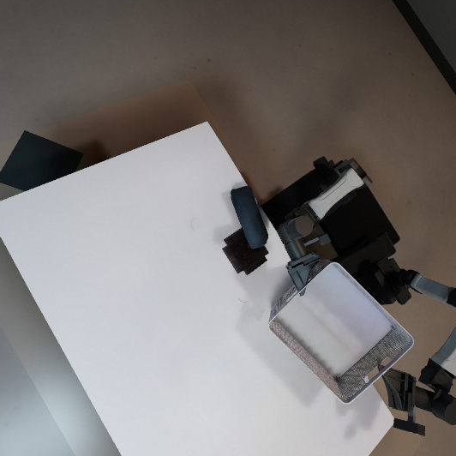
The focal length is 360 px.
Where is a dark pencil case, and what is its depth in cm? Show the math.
Position in the image: (249, 219)
Endpoints: (239, 187), (260, 246)
Size in the image = √((260 − 239)² + (246 − 187)²) = 63 px
True size ≈ 21.2 cm
Depth = focal length × true size ÷ size in the image = 360 × 21.2 ÷ 63 = 121.1 cm
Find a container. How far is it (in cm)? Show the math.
Position in the image: (310, 323)
Endpoints: (304, 364), (372, 296)
Size in the image = √((372 − 304)² + (364 − 296)²) = 96 px
True size ≈ 28.6 cm
Depth = focal length × true size ÷ size in the image = 360 × 28.6 ÷ 96 = 107.2 cm
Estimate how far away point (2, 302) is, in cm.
157.9
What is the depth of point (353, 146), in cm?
267.3
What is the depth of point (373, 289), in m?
1.543
